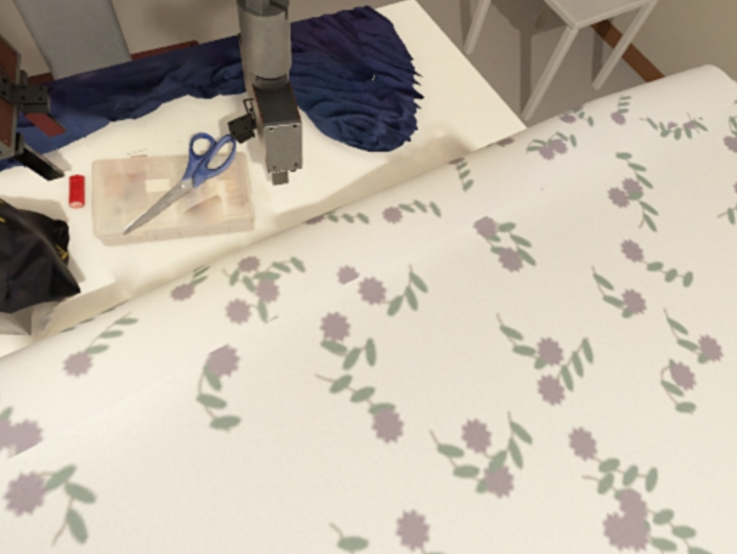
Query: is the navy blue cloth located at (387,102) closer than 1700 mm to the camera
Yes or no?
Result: Yes.
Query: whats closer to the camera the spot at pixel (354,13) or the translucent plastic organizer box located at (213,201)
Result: The translucent plastic organizer box located at (213,201).
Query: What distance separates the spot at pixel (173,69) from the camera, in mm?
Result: ~892 mm.
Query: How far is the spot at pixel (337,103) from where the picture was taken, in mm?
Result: ~864 mm.
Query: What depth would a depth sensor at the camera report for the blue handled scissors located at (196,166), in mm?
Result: ~765 mm.
